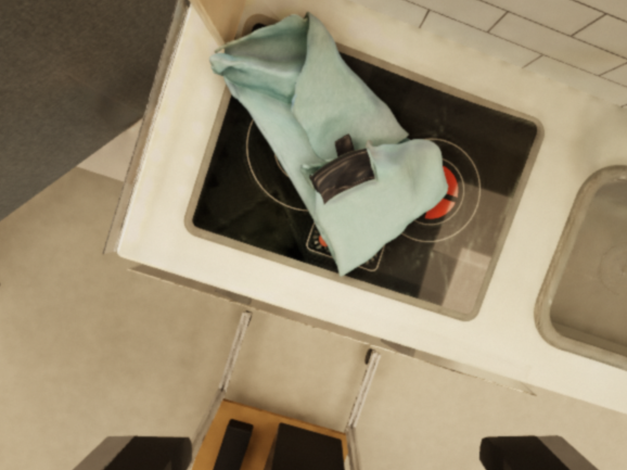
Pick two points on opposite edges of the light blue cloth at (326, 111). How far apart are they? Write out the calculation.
Physical span ≈ 19.6 cm
Endpoints: (273, 25), (402, 232)
Span in pixels = √((402 - 273)² + (232 - 25)²) = 244 px
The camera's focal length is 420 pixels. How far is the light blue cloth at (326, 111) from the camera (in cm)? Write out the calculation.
Depth = focal length × physical span / span in pixels = 420 × 19.6 / 244 = 33.7 cm
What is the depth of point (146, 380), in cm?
107.5
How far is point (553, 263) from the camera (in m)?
0.393
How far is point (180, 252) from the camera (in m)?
0.374
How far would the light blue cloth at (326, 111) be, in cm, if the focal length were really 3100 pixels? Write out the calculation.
Depth = focal length × physical span / span in pixels = 3100 × 19.6 / 244 = 249.0 cm
